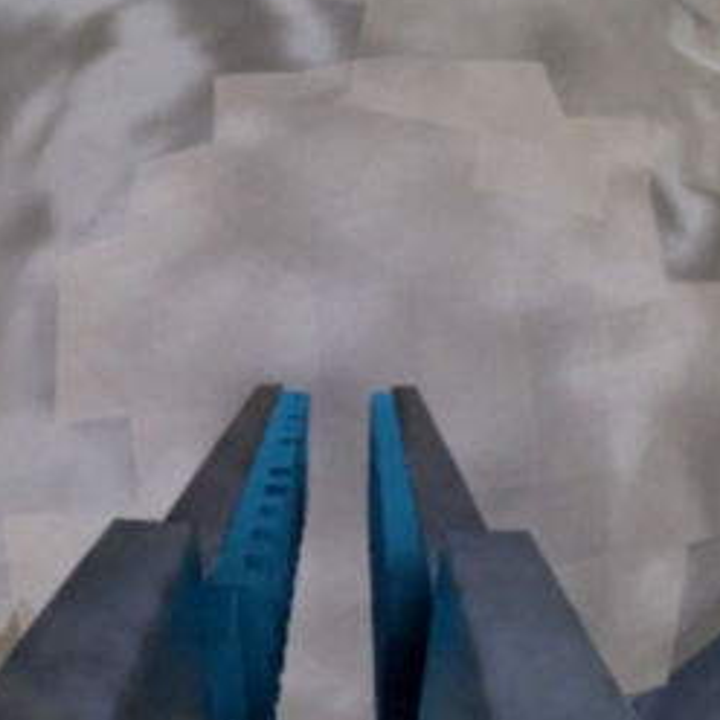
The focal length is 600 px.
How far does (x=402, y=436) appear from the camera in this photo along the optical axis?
0.216 feet

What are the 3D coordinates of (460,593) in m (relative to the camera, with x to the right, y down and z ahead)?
(0.005, 0.012, 0.029)

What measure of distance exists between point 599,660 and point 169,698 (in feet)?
0.073

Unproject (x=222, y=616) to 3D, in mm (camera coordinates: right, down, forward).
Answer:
(-10, 17, 38)

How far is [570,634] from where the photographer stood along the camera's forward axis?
2.6 centimetres

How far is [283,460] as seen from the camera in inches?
2.33

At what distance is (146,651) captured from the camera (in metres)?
0.024

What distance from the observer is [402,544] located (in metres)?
0.044

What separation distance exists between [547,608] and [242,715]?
0.027 meters

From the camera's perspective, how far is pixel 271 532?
0.046m

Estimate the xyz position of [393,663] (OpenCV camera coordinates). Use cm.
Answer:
(0.2, 2.1, 3.8)

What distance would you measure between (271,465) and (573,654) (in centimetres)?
3.9

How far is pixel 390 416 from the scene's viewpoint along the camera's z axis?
7.4 cm

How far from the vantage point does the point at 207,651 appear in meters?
0.036

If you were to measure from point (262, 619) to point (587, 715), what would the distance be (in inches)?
0.98

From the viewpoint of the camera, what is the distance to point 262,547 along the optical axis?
4.3 centimetres
